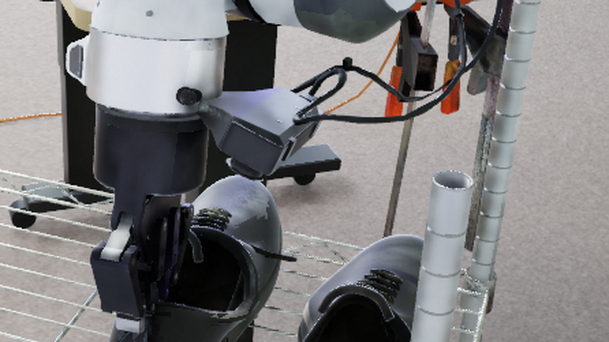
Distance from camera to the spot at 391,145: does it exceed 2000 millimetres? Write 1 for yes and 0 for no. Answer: 1
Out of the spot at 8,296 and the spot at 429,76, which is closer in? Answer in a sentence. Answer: When the spot at 8,296 and the spot at 429,76 are compared by distance to the camera, the closer is the spot at 429,76.
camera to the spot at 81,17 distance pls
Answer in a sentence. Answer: The spot at 81,17 lies at roughly 1103 millimetres from the camera.
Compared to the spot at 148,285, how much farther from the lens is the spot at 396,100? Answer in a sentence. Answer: The depth of the spot at 396,100 exceeds that of the spot at 148,285 by 542 millimetres.
